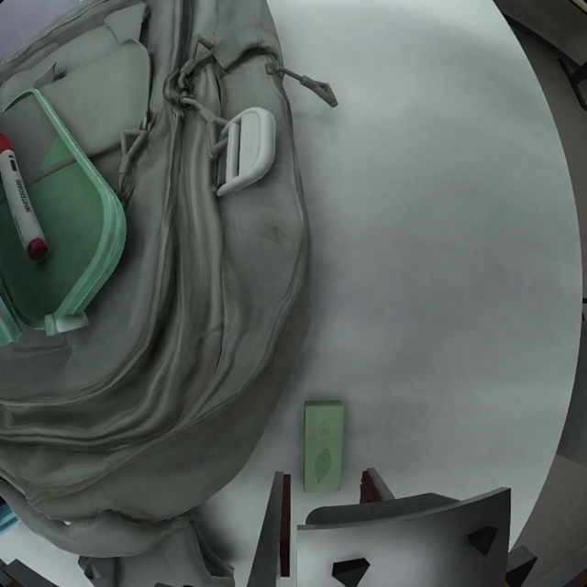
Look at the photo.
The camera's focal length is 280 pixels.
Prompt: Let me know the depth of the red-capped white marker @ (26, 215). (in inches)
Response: Around 4.3 inches.

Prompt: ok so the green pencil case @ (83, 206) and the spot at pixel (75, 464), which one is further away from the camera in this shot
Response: It would be the green pencil case @ (83, 206).

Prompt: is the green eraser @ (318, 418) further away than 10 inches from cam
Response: no

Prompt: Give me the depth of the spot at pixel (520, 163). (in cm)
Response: Close to 16.2 centimetres.

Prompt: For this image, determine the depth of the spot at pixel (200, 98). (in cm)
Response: Maybe 11.5 centimetres.

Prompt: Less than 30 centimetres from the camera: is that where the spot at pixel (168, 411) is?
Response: yes

